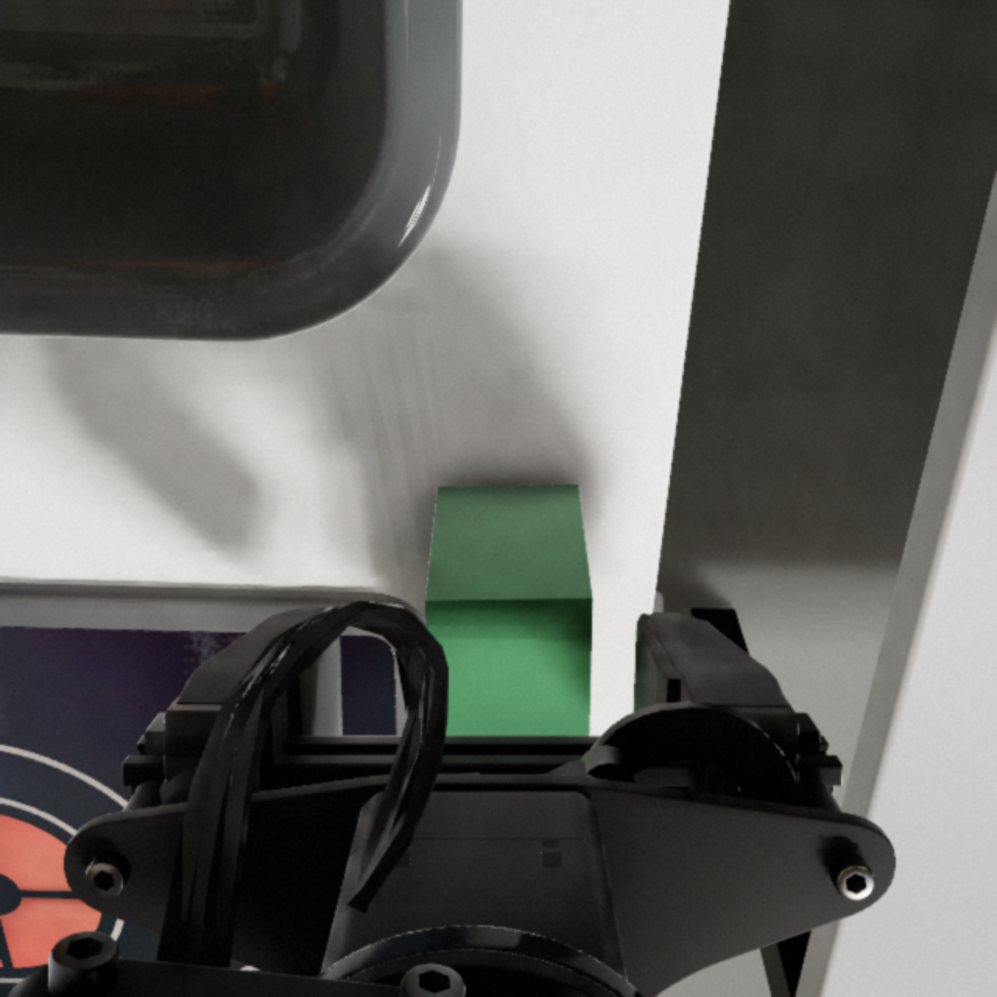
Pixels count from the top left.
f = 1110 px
In gripper coordinates, the vertical delta from the gripper's pointing axis to pixel (405, 349) is 5.6 centimetres up.
The camera sees pixel (405, 349) at a depth of 19.3 centimetres.
In the wrist camera view, aligning the jaws with pixel (50, 44) takes a move of 8.9 centimetres left and 11.4 centimetres up.
With respect to the gripper tips, the lateral displacement of pixel (24, 644) is 9.1 centimetres left.
The left-right offset of pixel (405, 349) with respect to the end effector is 1.4 centimetres left.
